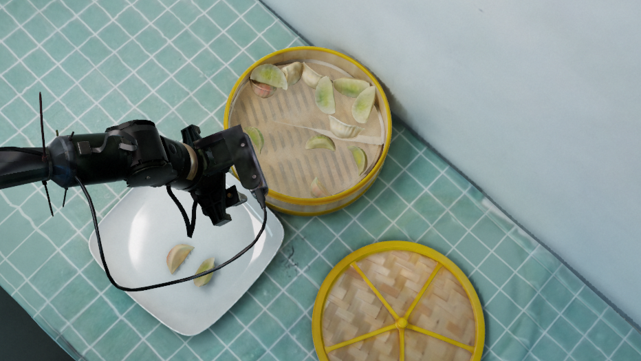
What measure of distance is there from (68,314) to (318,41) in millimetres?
580

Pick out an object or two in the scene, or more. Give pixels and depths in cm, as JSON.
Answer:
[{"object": "large green dumpling", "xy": [276, 76], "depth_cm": 122.6}, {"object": "bamboo steamer basket", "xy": [282, 55], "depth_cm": 123.7}, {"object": "white dumpling", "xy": [346, 133], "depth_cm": 121.6}]

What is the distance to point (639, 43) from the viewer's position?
2.496ft

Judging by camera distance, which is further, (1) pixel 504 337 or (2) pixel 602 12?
(1) pixel 504 337

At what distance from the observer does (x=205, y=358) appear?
114.5 centimetres

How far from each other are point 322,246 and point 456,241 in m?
0.210

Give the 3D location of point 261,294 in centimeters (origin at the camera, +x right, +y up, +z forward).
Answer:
(-9.0, -17.2, 117.9)

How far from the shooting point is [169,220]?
119.5 centimetres

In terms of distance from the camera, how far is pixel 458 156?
4.056ft

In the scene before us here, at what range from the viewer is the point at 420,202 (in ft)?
4.067

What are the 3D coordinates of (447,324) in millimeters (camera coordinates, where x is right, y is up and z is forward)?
(188, -212, 1159)

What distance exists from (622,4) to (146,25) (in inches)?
31.74

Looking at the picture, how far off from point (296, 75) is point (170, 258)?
34.8 cm

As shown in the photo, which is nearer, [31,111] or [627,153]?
[627,153]

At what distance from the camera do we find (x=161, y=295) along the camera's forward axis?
1160 millimetres

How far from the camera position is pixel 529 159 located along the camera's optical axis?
3.546 ft

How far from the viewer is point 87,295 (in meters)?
1.159
